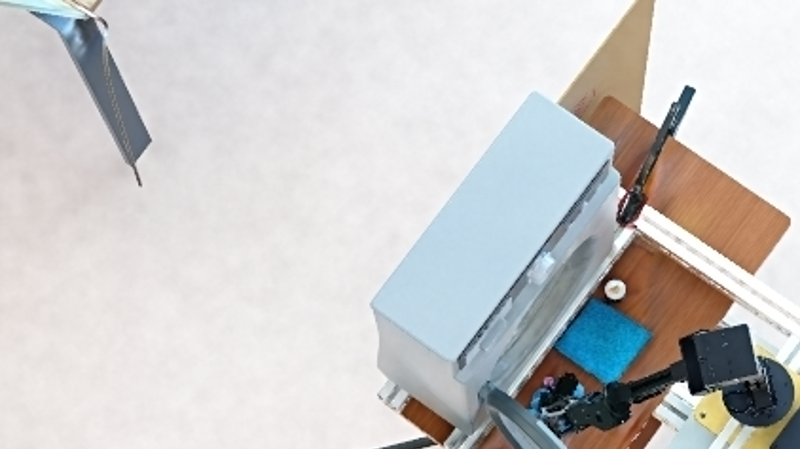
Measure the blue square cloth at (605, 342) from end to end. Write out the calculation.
Real size ≈ 10.2 cm
Opposite edges: (575, 320), (630, 361)
Size in pixels = sqrt((630 - 575)^2 + (361 - 320)^2) = 69 px
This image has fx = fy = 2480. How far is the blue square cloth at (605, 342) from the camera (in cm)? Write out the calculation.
Depth = focal length * real size / size in pixels = 2480 * 10.2 / 69 = 366.6 cm
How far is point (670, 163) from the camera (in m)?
3.734
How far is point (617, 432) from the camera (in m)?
3.638
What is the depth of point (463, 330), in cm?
319.1
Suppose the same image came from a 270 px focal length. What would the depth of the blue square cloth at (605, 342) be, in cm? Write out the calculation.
Depth = focal length * real size / size in pixels = 270 * 10.2 / 69 = 39.9 cm
